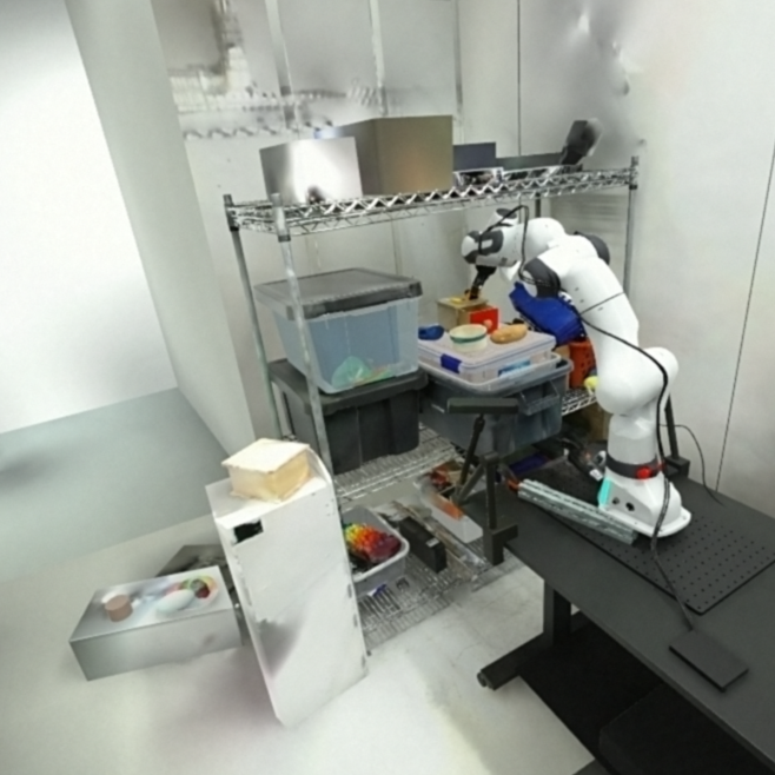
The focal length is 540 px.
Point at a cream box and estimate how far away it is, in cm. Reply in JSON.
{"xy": [280, 467], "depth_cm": 147.2}
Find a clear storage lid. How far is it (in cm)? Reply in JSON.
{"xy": [522, 348], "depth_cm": 178.7}
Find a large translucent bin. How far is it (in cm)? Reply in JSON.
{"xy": [386, 331], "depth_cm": 168.9}
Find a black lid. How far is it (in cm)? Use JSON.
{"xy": [338, 292], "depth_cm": 163.1}
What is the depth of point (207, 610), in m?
1.96
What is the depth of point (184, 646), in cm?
198.9
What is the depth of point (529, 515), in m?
1.46
